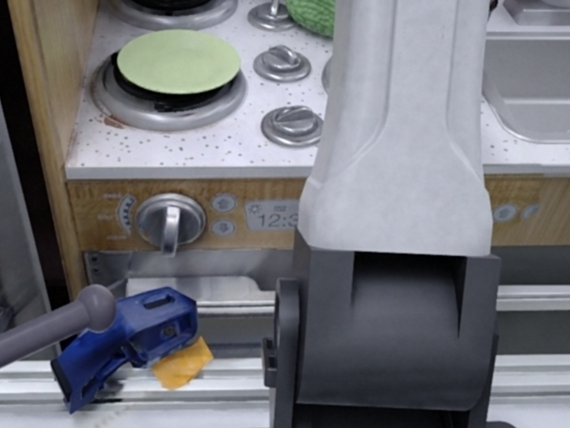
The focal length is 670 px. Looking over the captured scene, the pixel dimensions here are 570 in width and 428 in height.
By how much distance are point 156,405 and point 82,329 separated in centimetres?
7.4

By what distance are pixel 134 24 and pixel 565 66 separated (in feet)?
1.394

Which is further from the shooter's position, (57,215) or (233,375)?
(57,215)

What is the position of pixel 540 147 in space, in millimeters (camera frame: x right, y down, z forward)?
(198, -52, 544)

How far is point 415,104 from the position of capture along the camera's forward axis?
0.231m

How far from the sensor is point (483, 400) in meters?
0.260

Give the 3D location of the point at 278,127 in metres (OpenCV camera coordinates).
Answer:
(-0.005, -0.066, 0.519)

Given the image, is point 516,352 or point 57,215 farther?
point 516,352

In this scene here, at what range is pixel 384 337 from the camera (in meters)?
0.239

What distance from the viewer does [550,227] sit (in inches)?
22.94

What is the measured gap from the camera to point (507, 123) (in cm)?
55.9

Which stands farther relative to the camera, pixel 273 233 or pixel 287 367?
pixel 273 233

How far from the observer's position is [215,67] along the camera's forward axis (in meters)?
0.555

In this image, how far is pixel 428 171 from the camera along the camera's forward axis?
23.5cm

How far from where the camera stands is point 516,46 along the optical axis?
2.211ft

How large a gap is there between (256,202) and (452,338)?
301mm

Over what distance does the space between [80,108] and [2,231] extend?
4.73 inches
